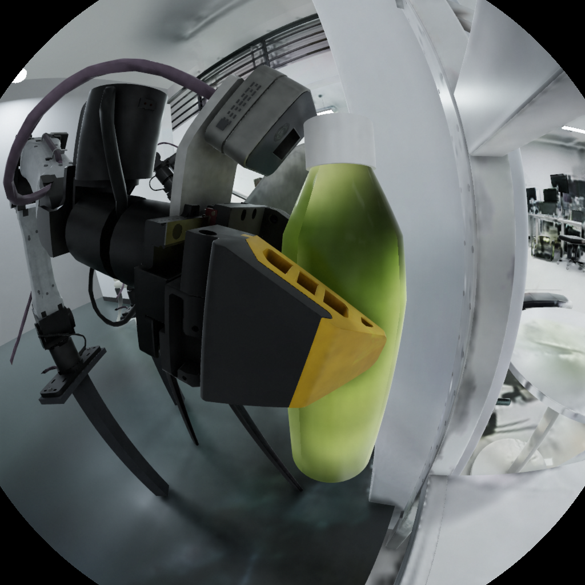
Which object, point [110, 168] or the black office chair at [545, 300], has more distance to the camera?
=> The black office chair at [545, 300].
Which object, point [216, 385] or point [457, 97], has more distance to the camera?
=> Point [457, 97].
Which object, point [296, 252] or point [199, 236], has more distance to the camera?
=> Point [296, 252].
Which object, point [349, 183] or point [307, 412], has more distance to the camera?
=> Point [307, 412].
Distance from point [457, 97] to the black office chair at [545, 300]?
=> Approx. 817 millimetres.
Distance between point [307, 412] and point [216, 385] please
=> Approx. 60 millimetres.
